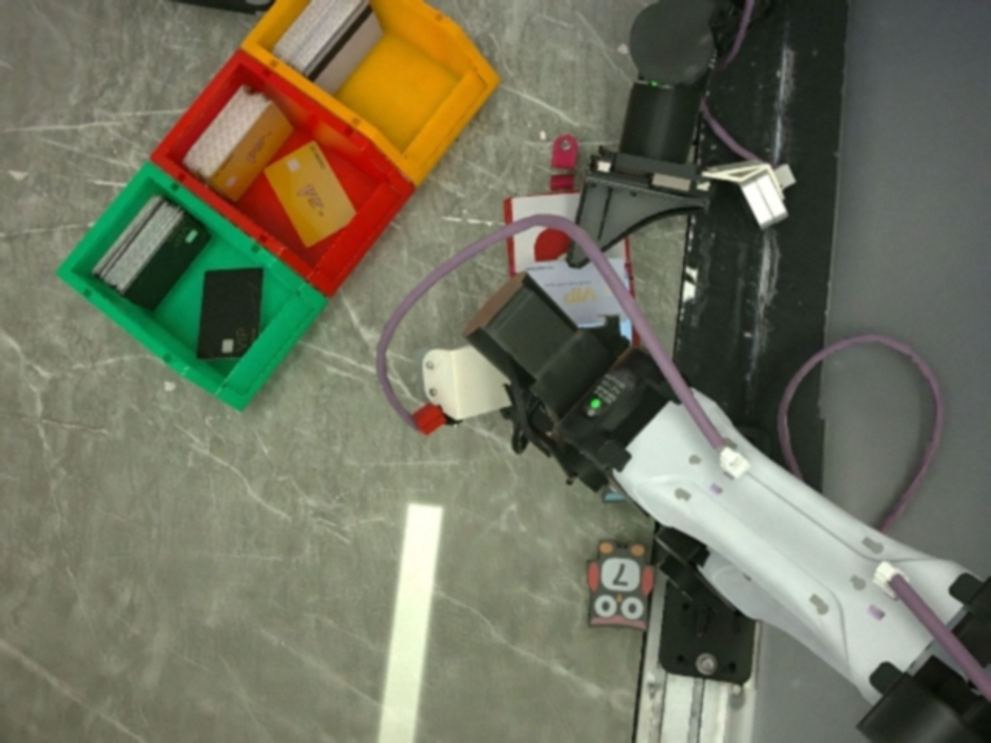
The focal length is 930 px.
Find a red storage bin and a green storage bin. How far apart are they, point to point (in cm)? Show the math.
Red storage bin: at (361, 163), depth ≈ 80.1 cm
Green storage bin: at (293, 319), depth ≈ 78.1 cm
Difference across the image ≈ 14.6 cm
Depth difference = 80.1 − 78.1 = 2.0 cm
Distance = √(difference across the image² + depth difference²) = √(14.6² + 2.0²) = 14.7 cm
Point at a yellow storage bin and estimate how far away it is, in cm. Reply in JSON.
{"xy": [425, 62], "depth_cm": 84.6}
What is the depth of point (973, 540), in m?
0.741
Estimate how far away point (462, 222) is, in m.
0.822
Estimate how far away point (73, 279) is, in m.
0.758
